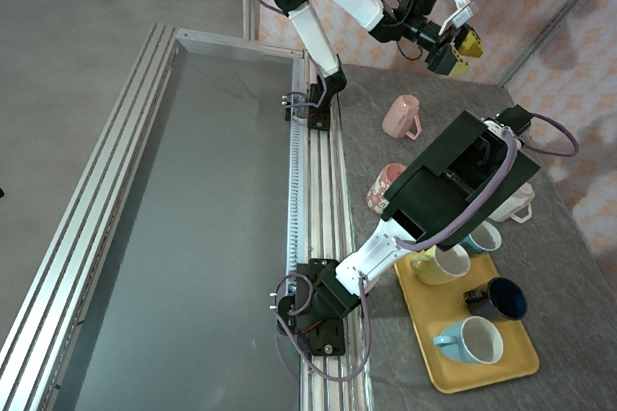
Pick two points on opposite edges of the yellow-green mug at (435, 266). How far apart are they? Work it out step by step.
Real span ≈ 11.8 cm
Opposite edges: (417, 274), (466, 253)
Span in pixels = √((466 − 417)² + (274 − 253)²) = 53 px
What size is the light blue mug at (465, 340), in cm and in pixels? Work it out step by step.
Real span ≈ 12.6 cm
Opposite edges: (433, 340), (502, 340)
Span in pixels = 502 − 433 = 69 px
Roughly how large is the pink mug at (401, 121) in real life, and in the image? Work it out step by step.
Real span ≈ 12.6 cm
Opposite edges: (400, 137), (405, 95)
Span in pixels = √((405 − 400)² + (137 − 95)²) = 42 px
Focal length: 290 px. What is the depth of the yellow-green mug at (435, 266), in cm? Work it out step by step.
Depth = focal length × real span / span in pixels = 290 × 11.8 / 53 = 64.6 cm
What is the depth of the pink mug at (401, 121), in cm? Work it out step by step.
Depth = focal length × real span / span in pixels = 290 × 12.6 / 42 = 87.0 cm
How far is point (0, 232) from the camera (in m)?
1.312
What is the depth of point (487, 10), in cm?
97.8
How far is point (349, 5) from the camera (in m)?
0.654
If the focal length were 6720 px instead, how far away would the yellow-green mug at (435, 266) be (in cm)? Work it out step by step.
Depth = focal length × real span / span in pixels = 6720 × 11.8 / 53 = 1496.2 cm
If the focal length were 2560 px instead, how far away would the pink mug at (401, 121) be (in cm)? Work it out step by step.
Depth = focal length × real span / span in pixels = 2560 × 12.6 / 42 = 768.0 cm
